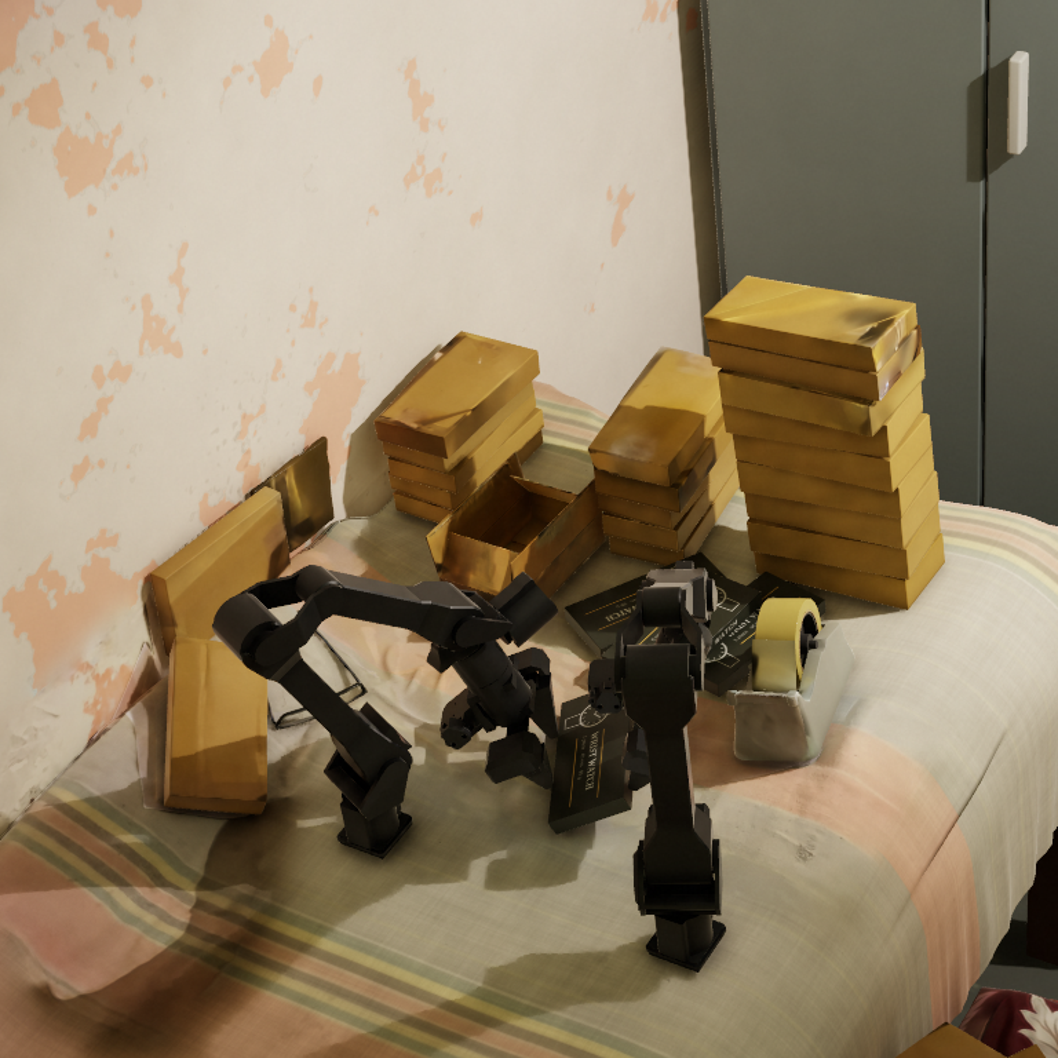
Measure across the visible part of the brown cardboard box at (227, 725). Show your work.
Real span ~ 11.6 cm
Edges: (166, 723), (266, 727)
Span in pixels = sqrt((266 - 166)**2 + (727 - 723)**2) = 100 px
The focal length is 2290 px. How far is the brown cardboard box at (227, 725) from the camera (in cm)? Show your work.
Depth = focal length * real span / span in pixels = 2290 * 11.6 / 100 = 265.6 cm
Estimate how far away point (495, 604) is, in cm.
254.2
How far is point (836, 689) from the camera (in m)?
2.659
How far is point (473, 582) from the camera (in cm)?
285.6
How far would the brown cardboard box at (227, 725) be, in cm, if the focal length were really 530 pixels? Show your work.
Depth = focal length * real span / span in pixels = 530 * 11.6 / 100 = 61.5 cm
